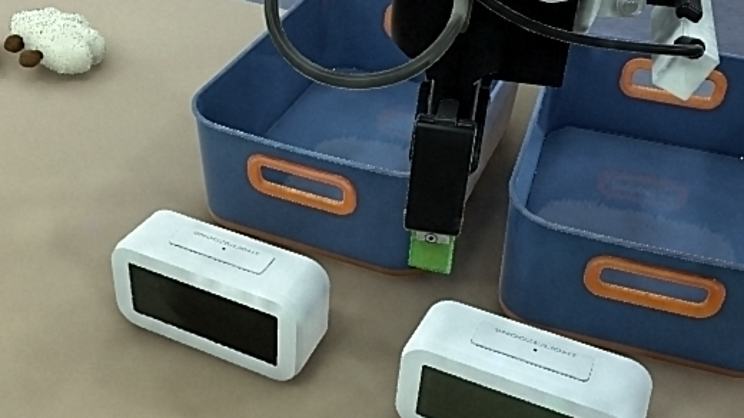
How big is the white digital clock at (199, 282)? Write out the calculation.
Actual size ≈ 14.4 cm
Endpoints: (114, 249), (325, 332)
Size in pixels = √((325 - 114)² + (332 - 249)²) = 227 px
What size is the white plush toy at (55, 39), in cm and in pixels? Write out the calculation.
Actual size ≈ 9.4 cm
Endpoints: (10, 32), (105, 48)
Size in pixels = √((105 - 10)² + (48 - 32)²) = 96 px
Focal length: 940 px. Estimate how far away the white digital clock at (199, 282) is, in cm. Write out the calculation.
Depth = focal length · actual size / size in pixels = 940 · 14.4 / 227 = 59.6 cm
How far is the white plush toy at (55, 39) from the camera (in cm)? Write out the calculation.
Depth = focal length · actual size / size in pixels = 940 · 9.4 / 96 = 92.0 cm
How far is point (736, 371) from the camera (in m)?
0.604
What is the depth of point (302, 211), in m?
0.671
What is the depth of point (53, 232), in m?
0.710
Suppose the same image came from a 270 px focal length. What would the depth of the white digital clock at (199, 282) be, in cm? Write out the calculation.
Depth = focal length · actual size / size in pixels = 270 · 14.4 / 227 = 17.1 cm
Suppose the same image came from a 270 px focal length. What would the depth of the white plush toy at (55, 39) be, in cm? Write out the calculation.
Depth = focal length · actual size / size in pixels = 270 · 9.4 / 96 = 26.4 cm
